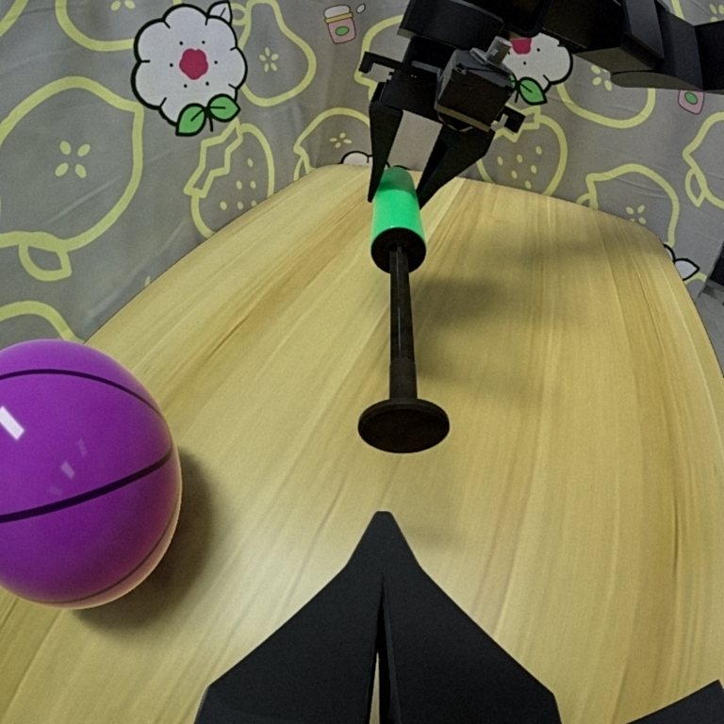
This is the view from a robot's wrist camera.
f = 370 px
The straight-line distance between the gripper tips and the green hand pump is 1.2 inches.
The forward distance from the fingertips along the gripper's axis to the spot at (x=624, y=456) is 3.9 inches.
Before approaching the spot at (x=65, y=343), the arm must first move 5.5 inches left and 1.8 inches up.
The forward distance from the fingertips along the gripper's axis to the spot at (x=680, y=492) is 2.7 inches.
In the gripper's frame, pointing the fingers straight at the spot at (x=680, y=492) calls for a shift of 8.1 inches right and 2.5 inches down.
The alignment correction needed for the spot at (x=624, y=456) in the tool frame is 6.5 inches right and 1.9 inches down.
